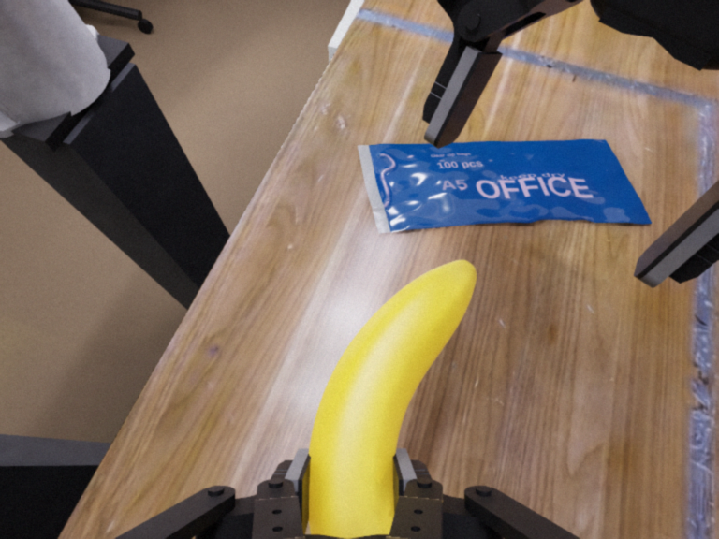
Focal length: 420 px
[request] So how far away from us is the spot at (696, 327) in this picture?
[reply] 40.3 centimeters
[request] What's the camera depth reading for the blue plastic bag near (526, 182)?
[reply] 46.2 centimeters
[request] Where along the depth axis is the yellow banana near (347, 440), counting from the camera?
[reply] 16.3 centimeters
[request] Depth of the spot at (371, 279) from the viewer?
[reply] 42.1 centimeters
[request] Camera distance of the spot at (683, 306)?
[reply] 41.2 centimeters
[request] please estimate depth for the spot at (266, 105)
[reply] 167.2 centimeters
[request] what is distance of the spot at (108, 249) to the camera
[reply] 140.3 centimeters
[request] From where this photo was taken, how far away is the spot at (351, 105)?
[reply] 51.7 centimeters
